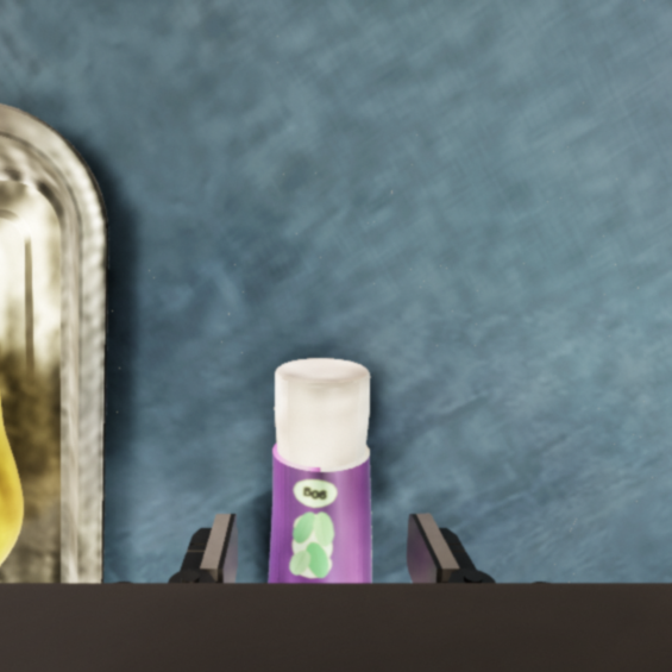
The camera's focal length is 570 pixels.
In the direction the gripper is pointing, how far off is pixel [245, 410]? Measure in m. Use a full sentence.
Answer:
Looking down the gripper's axis, the fingertips are behind pixel [245, 410] by 0.028m.
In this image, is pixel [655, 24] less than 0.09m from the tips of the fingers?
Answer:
No
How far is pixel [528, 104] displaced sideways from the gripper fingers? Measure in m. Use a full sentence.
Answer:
Relative to the jaws, the side-to-side position of pixel [528, 104] is 0.069m to the right.
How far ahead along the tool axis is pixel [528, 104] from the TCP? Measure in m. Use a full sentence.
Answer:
Along the gripper's pointing direction, pixel [528, 104] lies ahead of the fingertips by 0.030m.
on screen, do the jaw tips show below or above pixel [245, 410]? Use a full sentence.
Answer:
The jaw tips appear below pixel [245, 410] in the shot.
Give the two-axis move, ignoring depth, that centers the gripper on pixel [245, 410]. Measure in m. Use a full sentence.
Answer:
For the TCP to aim directly at pixel [245, 410], the required in-plane correction is 0.028m to the left and 0.038m up.
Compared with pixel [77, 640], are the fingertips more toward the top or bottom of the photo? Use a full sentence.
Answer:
The fingertips are closer to the top edge than pixel [77, 640].
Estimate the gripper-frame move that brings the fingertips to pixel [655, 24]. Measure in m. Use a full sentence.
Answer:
In the end effector's own frame, reaching pixel [655, 24] takes a move of 0.109m to the right, 0.171m up and 0.030m forward.
